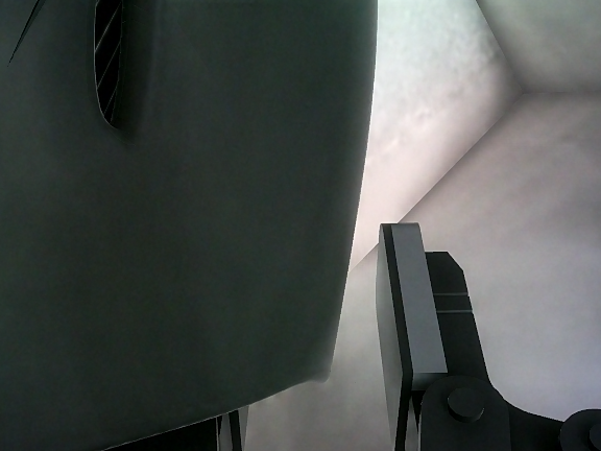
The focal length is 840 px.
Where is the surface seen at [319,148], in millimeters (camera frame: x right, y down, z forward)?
(3, -12, 129)

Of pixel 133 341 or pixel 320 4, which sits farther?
pixel 320 4

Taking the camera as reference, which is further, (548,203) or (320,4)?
(548,203)

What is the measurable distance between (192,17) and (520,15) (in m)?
0.146

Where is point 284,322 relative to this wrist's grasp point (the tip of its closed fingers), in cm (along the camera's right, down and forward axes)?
(-0.5, 0.3, -3.1)

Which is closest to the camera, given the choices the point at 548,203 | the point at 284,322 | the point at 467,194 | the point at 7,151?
the point at 7,151

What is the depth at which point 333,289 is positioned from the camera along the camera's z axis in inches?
5.33

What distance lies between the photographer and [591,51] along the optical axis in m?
0.217

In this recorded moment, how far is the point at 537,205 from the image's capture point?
20.4cm

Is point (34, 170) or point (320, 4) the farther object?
point (320, 4)

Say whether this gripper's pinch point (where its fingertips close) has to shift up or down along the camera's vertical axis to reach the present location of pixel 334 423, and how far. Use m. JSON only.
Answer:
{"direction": "down", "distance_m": 0.034}

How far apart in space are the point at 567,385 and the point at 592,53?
0.098 m

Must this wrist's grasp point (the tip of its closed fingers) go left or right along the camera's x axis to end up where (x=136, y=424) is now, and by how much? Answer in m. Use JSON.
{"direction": "left", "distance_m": 0.023}

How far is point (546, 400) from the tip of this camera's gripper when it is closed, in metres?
0.051

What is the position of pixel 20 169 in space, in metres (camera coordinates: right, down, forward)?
(-0.031, -0.006, 0.093)

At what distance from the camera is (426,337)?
0.127m

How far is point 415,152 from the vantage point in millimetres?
235

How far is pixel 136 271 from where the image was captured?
0.103m

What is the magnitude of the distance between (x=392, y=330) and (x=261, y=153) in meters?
0.037

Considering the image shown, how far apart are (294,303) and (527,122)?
0.136 metres

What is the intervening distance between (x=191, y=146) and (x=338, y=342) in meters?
0.109

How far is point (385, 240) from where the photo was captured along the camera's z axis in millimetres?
145

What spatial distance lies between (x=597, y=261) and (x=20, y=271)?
126 mm

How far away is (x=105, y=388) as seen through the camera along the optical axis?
0.099 m

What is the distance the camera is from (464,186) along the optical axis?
0.754 ft

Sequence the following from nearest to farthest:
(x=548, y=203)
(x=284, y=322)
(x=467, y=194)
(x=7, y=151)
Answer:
1. (x=7, y=151)
2. (x=284, y=322)
3. (x=548, y=203)
4. (x=467, y=194)

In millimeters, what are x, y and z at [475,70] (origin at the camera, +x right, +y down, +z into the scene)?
(51, -45, 242)
